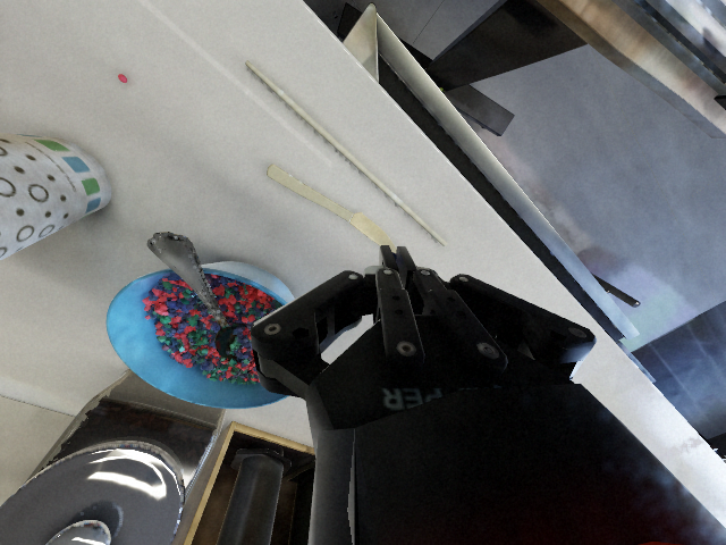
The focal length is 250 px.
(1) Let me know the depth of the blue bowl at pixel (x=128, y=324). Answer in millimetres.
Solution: approx. 221 mm
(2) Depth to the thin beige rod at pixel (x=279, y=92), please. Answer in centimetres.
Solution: approx. 18 cm
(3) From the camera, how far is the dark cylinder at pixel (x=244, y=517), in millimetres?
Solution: approx. 320 mm
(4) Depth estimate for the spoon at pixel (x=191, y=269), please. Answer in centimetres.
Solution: approx. 17 cm
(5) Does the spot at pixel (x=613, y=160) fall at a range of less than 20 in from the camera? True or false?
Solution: false
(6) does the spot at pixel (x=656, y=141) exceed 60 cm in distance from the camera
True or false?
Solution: true
